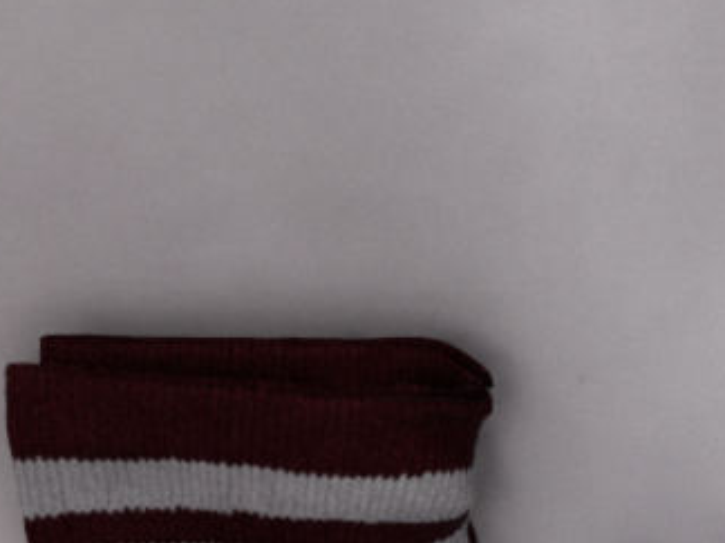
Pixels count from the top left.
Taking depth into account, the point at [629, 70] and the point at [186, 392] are 80 mm apart.
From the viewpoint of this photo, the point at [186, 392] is 191 mm away.
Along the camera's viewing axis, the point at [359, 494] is 199 mm out.
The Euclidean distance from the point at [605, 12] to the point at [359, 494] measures 81 mm.
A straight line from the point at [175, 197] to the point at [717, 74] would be 84 mm long.
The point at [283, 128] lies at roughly 197 mm from the camera.
